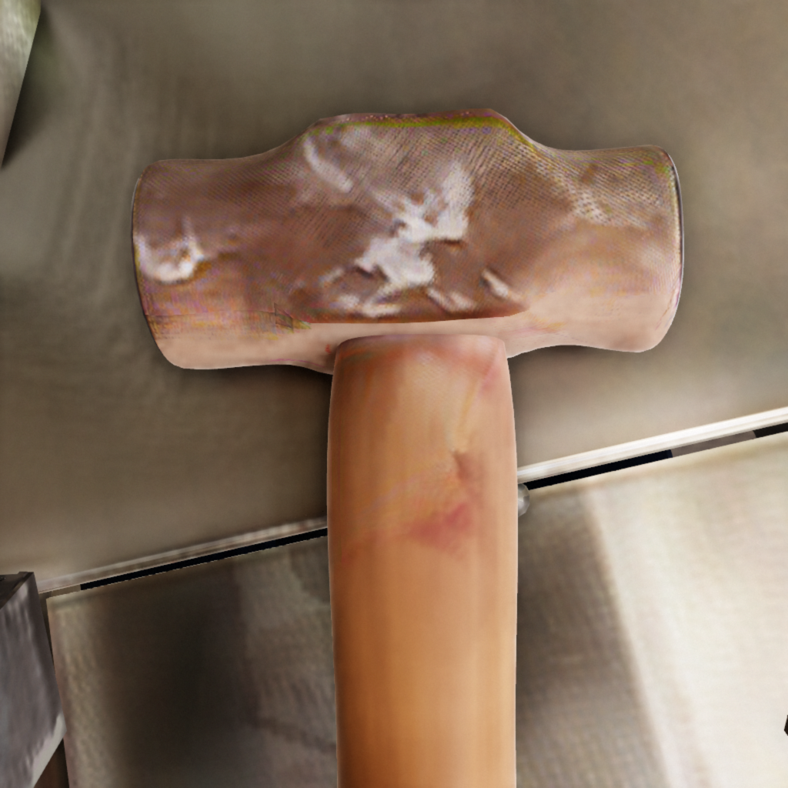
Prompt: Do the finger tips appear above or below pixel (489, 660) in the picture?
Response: above

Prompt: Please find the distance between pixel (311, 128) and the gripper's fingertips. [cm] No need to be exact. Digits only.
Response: 7

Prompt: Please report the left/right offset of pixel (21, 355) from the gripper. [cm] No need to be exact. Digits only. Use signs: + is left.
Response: 7

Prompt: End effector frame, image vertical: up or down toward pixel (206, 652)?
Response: down

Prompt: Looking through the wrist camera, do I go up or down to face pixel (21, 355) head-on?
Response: up

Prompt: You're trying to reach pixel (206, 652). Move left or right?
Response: left

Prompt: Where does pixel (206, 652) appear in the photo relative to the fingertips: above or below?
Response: below

